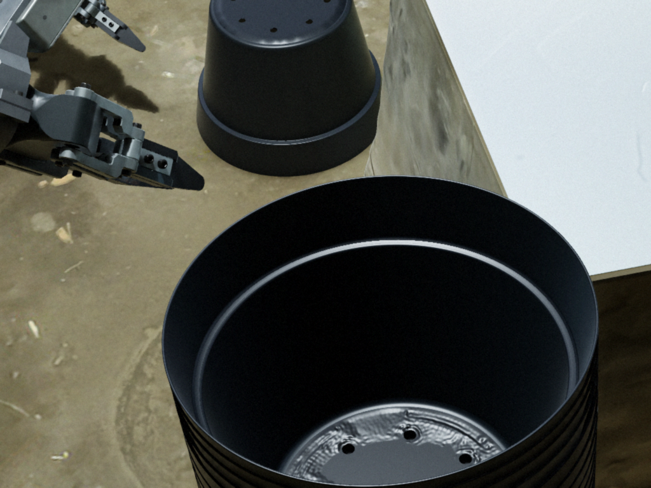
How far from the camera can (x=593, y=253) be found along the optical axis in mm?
943

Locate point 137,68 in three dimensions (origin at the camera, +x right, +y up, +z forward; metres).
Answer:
(-0.227, 0.211, 1.666)

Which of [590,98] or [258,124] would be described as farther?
[258,124]

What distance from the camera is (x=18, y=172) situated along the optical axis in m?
1.56

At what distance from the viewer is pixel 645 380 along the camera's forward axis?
3.382 feet

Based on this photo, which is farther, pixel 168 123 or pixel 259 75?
pixel 168 123

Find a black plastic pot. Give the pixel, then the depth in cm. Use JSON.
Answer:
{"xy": [416, 347], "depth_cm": 84.4}

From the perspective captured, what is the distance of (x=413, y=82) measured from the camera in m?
1.19

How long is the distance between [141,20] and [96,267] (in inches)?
16.00

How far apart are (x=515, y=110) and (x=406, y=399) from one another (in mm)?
280

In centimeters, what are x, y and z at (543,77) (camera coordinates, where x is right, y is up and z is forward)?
(16.8, 12.9, 106.6)

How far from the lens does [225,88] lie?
149.6 centimetres

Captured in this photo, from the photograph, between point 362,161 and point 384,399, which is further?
point 362,161

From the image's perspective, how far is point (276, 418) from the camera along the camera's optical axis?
0.83m

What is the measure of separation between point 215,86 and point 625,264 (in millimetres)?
687

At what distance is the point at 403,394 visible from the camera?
864mm

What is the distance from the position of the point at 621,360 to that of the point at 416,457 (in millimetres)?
238

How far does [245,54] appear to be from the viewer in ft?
4.76
